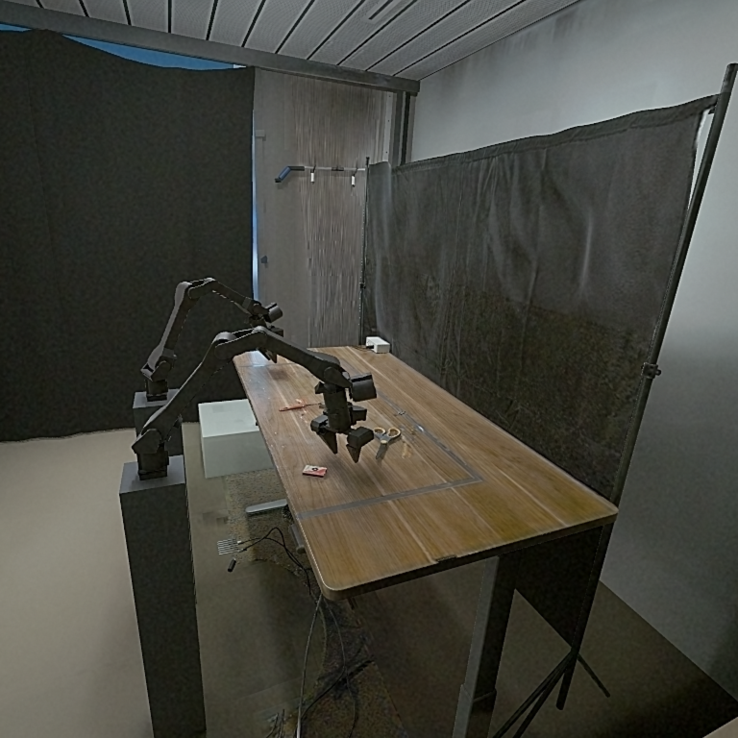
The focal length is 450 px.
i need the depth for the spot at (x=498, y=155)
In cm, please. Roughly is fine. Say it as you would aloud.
One hundred forty-three centimetres.
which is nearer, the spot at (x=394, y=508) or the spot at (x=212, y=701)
The spot at (x=394, y=508).
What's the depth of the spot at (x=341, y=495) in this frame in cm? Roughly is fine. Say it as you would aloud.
One hundred seven centimetres.
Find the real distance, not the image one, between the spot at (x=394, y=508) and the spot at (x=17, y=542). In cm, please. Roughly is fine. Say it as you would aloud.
Two hundred two centimetres.
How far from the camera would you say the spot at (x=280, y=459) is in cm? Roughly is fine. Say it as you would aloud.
One hundred twenty centimetres.
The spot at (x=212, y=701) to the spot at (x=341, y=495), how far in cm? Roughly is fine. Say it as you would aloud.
Ninety-six centimetres.
